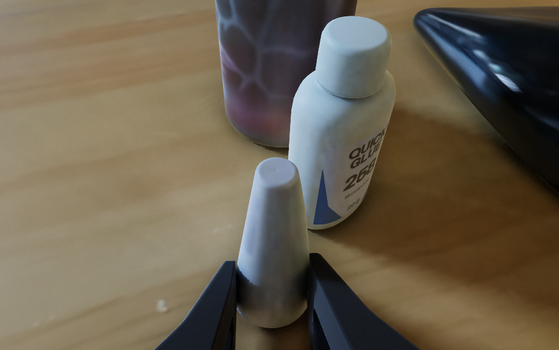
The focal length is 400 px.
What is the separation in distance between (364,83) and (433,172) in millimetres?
76

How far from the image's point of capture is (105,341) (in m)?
0.116

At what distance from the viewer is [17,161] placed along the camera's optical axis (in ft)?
0.518

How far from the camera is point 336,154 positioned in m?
0.110

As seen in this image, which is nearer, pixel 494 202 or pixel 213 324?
pixel 213 324

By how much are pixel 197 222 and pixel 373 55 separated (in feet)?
0.273

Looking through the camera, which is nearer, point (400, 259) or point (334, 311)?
point (334, 311)

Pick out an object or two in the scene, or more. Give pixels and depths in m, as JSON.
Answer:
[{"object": "white nozzle cap", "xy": [263, 265], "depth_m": 0.098}]

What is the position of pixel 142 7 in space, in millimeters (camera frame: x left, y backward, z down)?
(80, -235, -98)

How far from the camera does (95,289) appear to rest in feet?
0.414

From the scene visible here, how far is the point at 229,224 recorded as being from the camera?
0.142 meters

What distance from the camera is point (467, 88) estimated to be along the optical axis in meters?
0.179

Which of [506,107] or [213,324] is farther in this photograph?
[506,107]

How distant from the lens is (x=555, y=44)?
0.497ft

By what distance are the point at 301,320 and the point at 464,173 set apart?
0.291ft

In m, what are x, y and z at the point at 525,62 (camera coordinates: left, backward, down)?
(-0.094, -0.154, -0.043)

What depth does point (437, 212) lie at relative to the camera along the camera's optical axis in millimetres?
148

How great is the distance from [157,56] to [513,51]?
0.530ft
